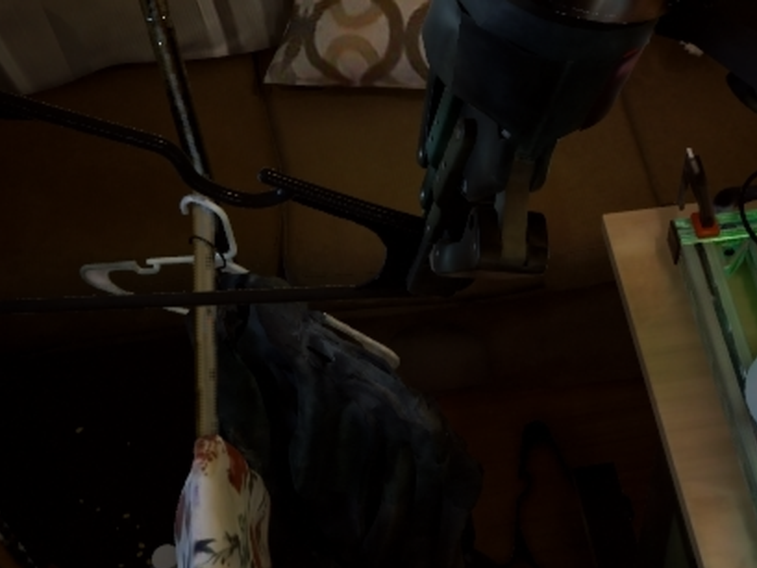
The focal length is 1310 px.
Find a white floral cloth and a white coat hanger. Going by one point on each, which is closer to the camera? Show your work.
White floral cloth: at (239, 561), depth ≈ 117.8 cm
White coat hanger: at (100, 276), depth ≈ 158.2 cm
Comparison: 117.8 < 158.2
Closer to the camera: white floral cloth
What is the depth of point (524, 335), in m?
2.088
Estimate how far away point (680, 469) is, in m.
1.326
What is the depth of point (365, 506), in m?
1.538
